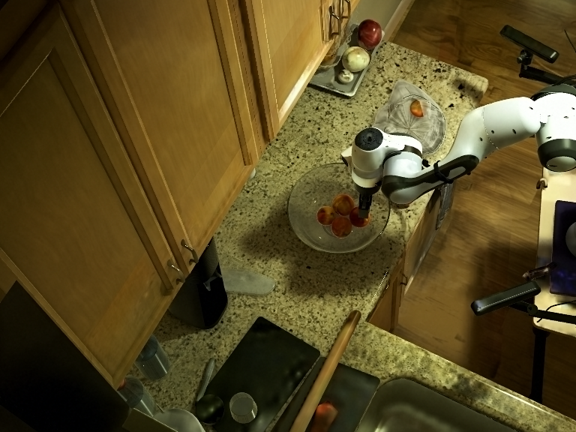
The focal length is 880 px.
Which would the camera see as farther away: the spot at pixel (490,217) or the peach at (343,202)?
the spot at pixel (490,217)
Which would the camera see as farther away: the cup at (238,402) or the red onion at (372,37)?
the red onion
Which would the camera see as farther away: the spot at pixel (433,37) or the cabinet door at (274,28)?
the spot at pixel (433,37)
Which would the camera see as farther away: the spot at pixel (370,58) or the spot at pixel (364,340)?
the spot at pixel (370,58)
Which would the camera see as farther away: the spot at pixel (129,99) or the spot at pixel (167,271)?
the spot at pixel (167,271)
